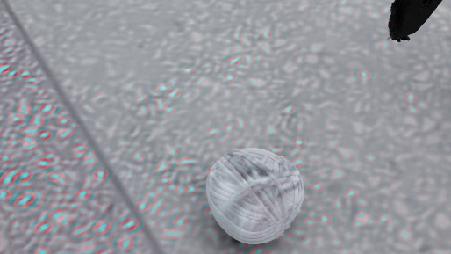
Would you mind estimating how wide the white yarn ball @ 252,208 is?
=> 0.075 metres
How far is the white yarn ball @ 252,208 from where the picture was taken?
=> 0.509 metres
